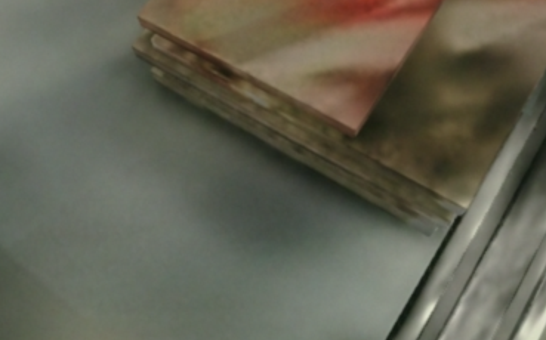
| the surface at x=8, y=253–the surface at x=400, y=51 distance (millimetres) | 245 |
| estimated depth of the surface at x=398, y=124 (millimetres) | 286 |
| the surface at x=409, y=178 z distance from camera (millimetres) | 276 |
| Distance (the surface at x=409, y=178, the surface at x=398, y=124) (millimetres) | 28 |
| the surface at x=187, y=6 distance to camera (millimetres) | 306 |
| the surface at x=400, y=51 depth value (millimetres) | 290 |
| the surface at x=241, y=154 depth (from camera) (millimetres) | 341 |
